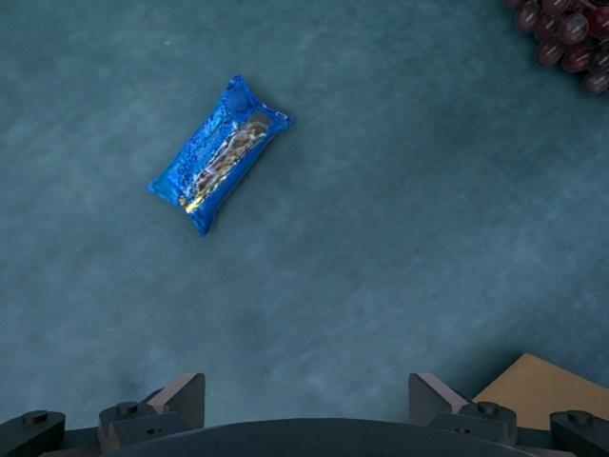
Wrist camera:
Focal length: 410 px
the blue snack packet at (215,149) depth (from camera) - 30.3 centimetres
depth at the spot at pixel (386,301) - 31.6 centimetres
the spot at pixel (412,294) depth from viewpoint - 31.5 centimetres
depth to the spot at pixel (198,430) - 2.2 centimetres
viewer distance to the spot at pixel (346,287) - 32.0 centimetres
